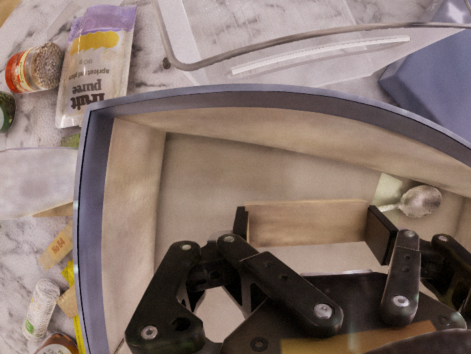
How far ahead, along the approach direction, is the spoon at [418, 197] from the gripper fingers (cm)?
5 centimeters from the fingertips.
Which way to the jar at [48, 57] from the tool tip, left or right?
Left.
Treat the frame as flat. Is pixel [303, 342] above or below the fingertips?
Pixel [303, 342] appears below the fingertips in the frame.
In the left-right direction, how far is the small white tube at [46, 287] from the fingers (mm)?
It's 256 millimeters left.
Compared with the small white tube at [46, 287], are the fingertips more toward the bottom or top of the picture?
The fingertips are closer to the top edge than the small white tube at [46, 287].
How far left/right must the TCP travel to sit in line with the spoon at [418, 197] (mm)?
Looks like 120 millimeters right.
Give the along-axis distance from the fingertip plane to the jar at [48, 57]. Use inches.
2 inches forward.
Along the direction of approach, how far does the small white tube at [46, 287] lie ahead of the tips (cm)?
That'd be 1 centimeter.
